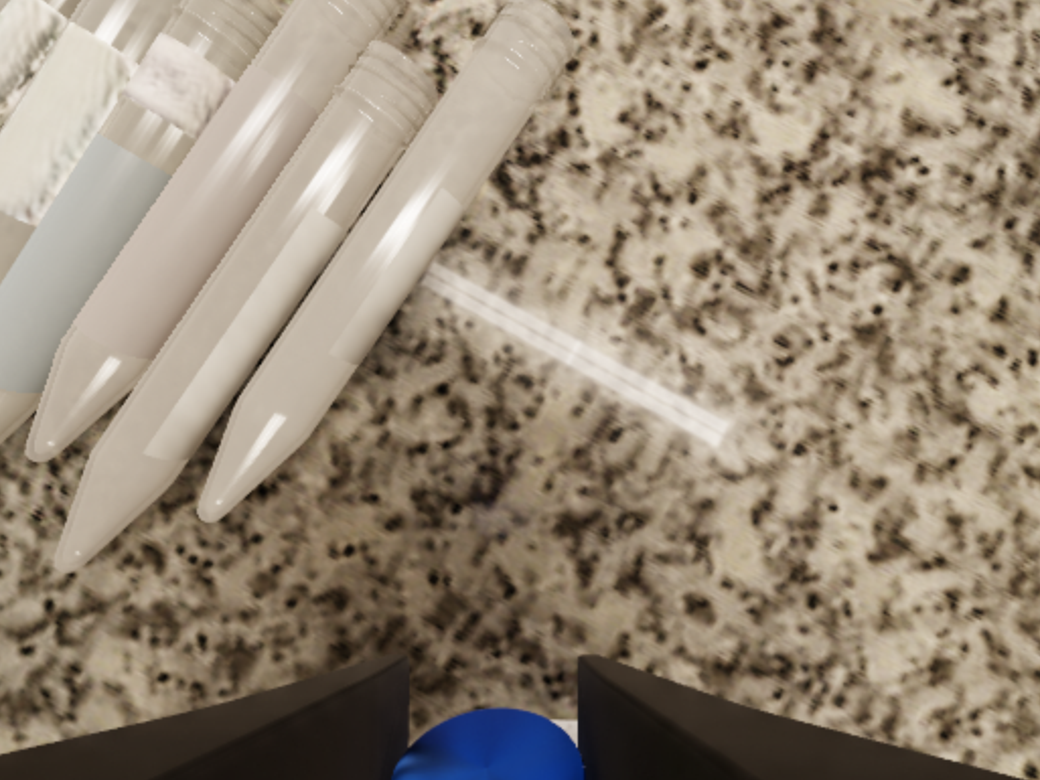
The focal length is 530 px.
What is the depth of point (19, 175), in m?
0.100
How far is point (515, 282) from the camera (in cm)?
11.3
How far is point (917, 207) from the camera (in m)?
0.114
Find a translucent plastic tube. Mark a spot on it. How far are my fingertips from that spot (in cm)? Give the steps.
Where the fingertips would meet: pixel (493, 713), depth ~ 6.3 cm
Translucent plastic tube: pixel (118, 479), depth ~ 9.6 cm
Ahead = object depth - fingertip depth = 9.6 - 6.3 = 3.3 cm
Right of the fingertips ~ -7.0 cm
Down from the fingertips ~ -1.9 cm
Distance = sqrt(ahead**2 + right**2 + down**2) = sqrt(3.3**2 + (-7.0)**2 + (-1.9)**2) = 8.0 cm
